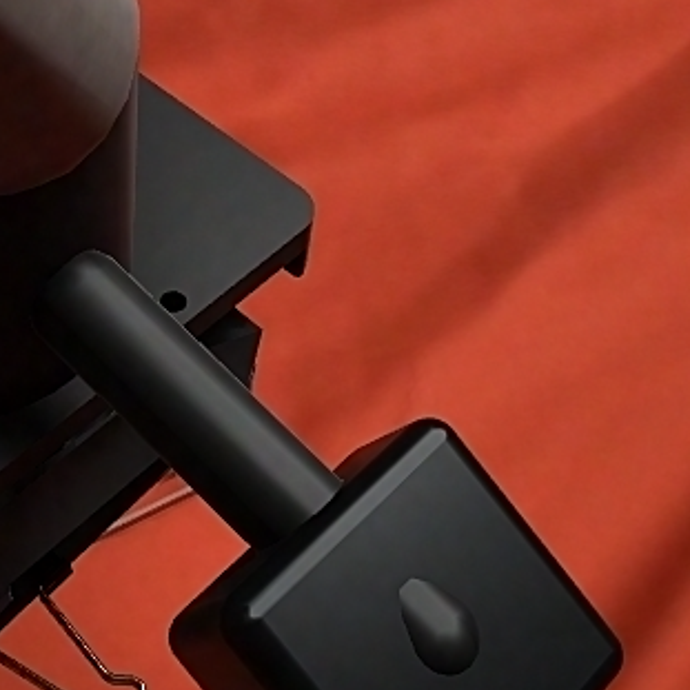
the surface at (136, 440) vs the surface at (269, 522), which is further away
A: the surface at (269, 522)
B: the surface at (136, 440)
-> B
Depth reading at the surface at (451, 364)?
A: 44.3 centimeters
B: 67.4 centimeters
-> A
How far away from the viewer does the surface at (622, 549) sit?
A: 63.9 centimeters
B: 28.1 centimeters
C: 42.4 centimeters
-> C
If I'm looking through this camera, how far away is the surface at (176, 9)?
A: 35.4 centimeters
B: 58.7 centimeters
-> B
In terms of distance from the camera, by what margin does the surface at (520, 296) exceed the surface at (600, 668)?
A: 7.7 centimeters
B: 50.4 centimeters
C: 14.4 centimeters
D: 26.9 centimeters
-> D
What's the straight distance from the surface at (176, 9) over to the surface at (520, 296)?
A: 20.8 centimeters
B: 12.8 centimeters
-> A
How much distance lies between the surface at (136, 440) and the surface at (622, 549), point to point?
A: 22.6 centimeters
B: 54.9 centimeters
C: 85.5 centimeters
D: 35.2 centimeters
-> A
